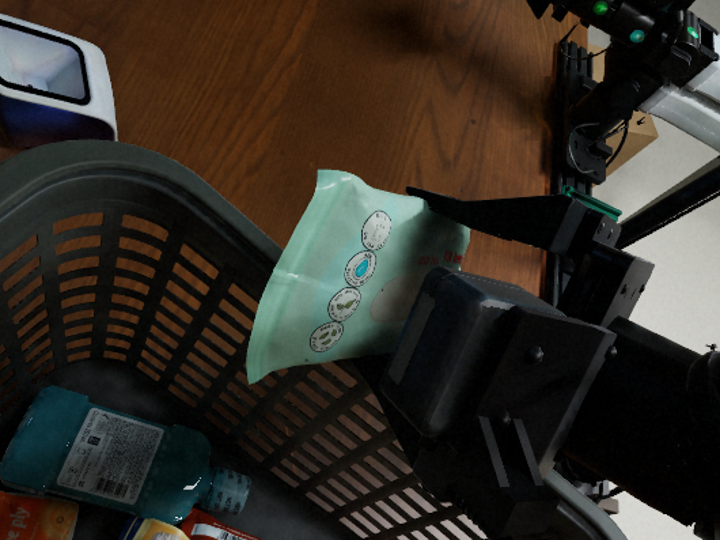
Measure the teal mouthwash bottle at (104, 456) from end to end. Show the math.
Real size ≈ 14.2 cm
Edges: (16, 432), (210, 487)
Size in pixels = √((210 − 16)² + (487 − 432)²) = 202 px
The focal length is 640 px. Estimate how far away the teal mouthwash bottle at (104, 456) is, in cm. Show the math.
Distance = focal length × real size / size in pixels = 640 × 14.2 / 202 = 45.0 cm
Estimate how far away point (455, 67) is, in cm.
93.9
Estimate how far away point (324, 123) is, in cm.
78.2
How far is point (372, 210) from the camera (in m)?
0.228
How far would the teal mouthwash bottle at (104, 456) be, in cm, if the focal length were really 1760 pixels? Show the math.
Distance = focal length × real size / size in pixels = 1760 × 14.2 / 202 = 123.7 cm
